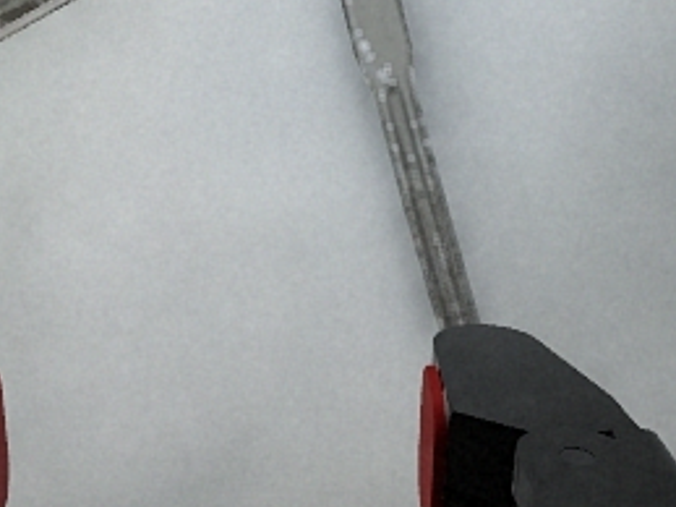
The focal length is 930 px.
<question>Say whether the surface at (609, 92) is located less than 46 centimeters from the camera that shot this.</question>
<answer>Yes.</answer>
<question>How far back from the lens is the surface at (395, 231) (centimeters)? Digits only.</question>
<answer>34.5</answer>
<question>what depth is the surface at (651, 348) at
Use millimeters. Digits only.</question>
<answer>294</answer>
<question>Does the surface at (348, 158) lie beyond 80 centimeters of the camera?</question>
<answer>No.</answer>
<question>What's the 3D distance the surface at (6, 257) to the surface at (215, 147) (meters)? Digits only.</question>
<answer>0.116</answer>
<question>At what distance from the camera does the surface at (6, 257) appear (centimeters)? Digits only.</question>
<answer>42.4</answer>
